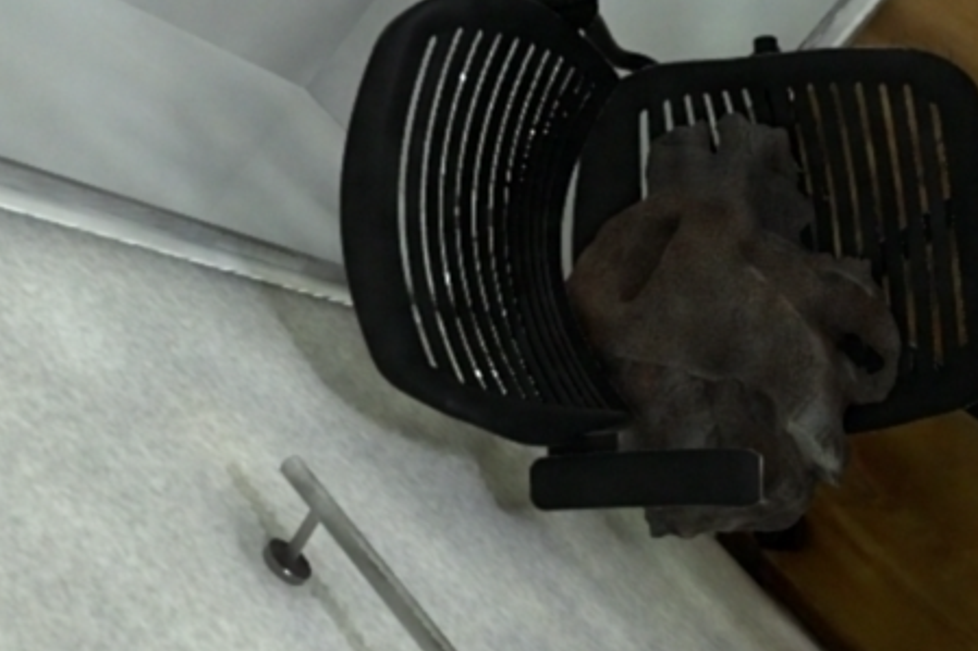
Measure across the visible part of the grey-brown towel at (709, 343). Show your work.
Real span ≈ 23.5 cm
Opposite edges: (607, 378), (816, 308)
Span in the image = sqrt((816 - 607)^2 + (378 - 308)^2) = 220 px
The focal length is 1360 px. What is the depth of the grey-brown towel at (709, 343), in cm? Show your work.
Depth = focal length * real span / span in the image = 1360 * 23.5 / 220 = 145.3 cm
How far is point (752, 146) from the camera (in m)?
1.507
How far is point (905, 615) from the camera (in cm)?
177.4
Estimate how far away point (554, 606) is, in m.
1.273
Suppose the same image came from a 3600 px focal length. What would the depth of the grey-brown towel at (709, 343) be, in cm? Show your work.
Depth = focal length * real span / span in the image = 3600 * 23.5 / 220 = 384.5 cm
